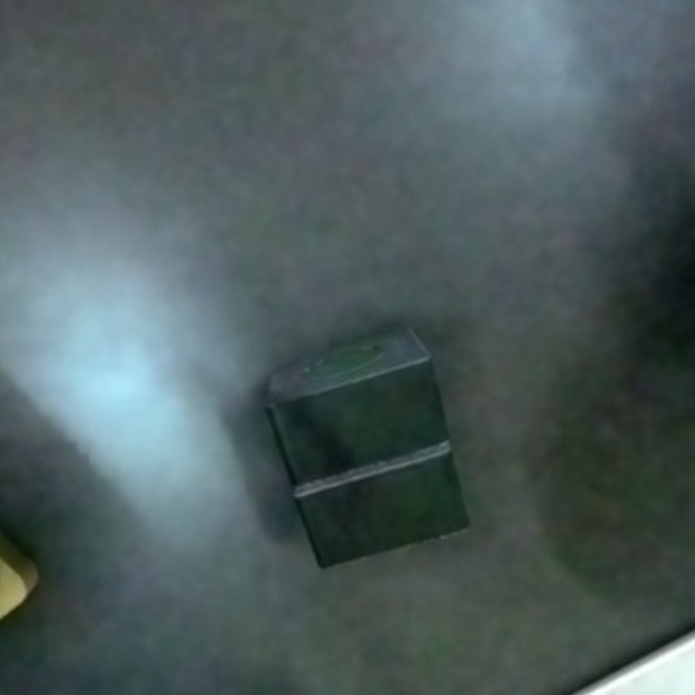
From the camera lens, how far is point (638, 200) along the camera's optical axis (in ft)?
0.570

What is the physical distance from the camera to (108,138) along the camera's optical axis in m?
0.164

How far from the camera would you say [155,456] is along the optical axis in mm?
177

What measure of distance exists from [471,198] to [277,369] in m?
0.063

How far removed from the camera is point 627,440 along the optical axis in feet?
0.604

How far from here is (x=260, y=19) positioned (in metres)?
0.162

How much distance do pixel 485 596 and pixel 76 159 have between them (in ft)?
0.538

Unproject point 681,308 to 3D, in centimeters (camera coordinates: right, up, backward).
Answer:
(8.4, 0.7, -17.9)

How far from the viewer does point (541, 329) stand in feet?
0.582

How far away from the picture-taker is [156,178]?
0.544 feet

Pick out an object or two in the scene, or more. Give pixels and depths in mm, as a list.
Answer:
- dark green block [372,414]: 140 mm

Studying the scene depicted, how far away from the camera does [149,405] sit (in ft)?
0.573

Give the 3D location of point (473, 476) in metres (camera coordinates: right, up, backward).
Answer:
(0.035, -0.039, -0.183)

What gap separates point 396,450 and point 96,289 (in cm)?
8.8
